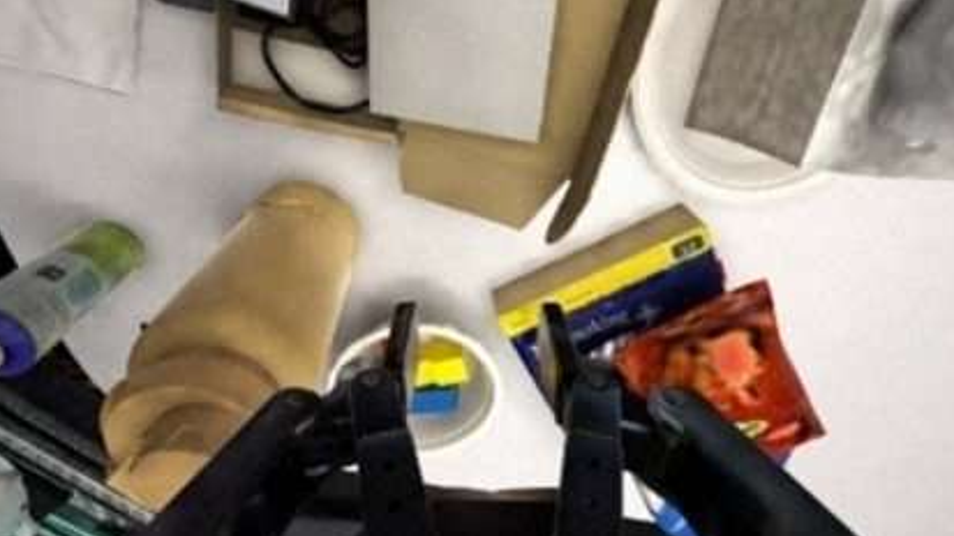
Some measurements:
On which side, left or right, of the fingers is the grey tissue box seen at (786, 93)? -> right
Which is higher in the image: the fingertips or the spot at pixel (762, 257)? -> the spot at pixel (762, 257)
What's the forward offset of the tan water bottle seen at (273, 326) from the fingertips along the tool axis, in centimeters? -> 5.2
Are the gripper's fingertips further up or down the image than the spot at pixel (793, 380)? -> up
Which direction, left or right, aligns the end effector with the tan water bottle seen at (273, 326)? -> left
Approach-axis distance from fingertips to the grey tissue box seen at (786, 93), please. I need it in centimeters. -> 16.3
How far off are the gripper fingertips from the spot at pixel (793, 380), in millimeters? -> 336
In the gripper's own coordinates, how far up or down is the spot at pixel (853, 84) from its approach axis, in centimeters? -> 6.1 up
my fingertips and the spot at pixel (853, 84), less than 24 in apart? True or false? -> true
